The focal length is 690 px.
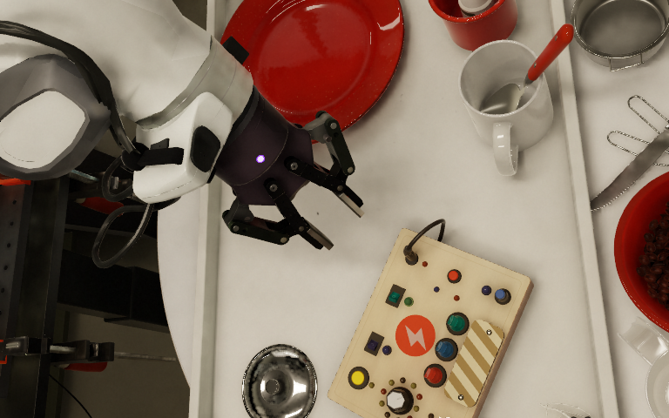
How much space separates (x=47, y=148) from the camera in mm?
476

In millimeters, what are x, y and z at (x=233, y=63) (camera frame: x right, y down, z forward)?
(-77, -110, 518)

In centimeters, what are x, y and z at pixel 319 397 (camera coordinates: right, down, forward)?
(-1.7, 20.4, 74.4)

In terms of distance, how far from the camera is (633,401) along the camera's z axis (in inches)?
24.88

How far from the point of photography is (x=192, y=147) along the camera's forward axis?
48.2 cm

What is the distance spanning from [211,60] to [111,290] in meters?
0.551

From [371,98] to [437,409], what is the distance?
350 millimetres

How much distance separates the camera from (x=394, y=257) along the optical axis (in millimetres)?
723

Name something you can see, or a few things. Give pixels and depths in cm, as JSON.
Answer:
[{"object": "red handled utensil", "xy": [506, 96], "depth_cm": 72.7}, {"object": "knife", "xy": [662, 141], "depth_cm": 67.8}]

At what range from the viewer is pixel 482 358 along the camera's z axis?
2.155ft

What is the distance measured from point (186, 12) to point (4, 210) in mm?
1336

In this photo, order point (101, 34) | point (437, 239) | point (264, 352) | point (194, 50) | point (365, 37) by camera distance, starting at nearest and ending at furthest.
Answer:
point (101, 34), point (194, 50), point (437, 239), point (264, 352), point (365, 37)

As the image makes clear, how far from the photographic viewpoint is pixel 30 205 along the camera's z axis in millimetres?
787

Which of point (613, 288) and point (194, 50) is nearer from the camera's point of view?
point (194, 50)

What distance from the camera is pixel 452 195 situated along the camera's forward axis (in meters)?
0.747

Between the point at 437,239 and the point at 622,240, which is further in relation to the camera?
the point at 437,239

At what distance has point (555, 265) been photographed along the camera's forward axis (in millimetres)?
687

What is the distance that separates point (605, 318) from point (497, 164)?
7.10 inches
